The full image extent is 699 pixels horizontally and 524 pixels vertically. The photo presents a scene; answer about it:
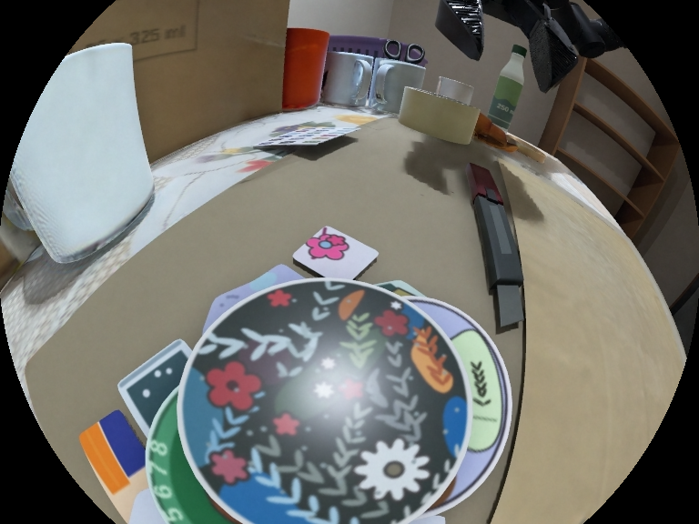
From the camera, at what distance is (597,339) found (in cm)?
6.2

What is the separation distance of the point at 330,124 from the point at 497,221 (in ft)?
0.628

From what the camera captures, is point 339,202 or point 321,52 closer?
point 339,202

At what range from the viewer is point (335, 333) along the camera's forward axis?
5.1cm

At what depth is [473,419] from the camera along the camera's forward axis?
0.140ft

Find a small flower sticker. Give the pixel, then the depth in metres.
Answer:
(332,249), 0.080 metres

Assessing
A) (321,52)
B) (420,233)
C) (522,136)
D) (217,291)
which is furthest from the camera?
(522,136)

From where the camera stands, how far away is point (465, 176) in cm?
15.6

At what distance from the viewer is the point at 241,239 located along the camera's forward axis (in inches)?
3.18

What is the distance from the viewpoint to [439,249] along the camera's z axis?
90 millimetres

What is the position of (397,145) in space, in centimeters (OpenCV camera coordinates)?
(4.0, -9.7, 18.2)

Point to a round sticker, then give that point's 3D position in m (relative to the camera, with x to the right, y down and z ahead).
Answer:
(276,411), at (-0.013, 0.027, 0.037)

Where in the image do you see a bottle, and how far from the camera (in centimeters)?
(503, 94), 29.2 centimeters

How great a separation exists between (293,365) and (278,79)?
287 millimetres

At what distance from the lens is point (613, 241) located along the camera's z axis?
5.84 inches

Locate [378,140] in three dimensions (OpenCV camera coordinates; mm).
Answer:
(24, -101, 184)

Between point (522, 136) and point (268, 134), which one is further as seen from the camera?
point (522, 136)

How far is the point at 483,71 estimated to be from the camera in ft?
3.791

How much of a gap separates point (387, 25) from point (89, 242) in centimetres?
209.4

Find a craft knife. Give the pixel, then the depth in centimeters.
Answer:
(501, 269), 7.6 centimeters

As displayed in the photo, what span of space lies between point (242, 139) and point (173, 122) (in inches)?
2.46
